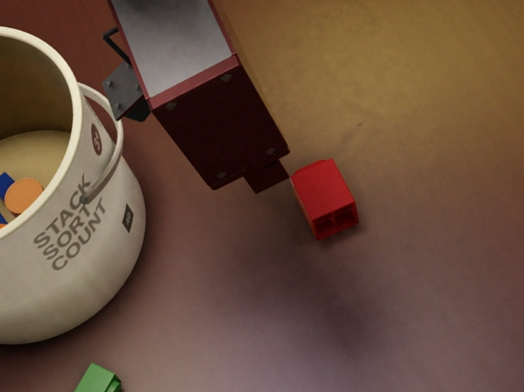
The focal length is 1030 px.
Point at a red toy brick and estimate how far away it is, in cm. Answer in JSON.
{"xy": [319, 185], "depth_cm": 69.1}
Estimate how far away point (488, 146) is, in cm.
71.4
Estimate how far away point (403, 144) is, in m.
0.729
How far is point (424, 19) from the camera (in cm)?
77.7
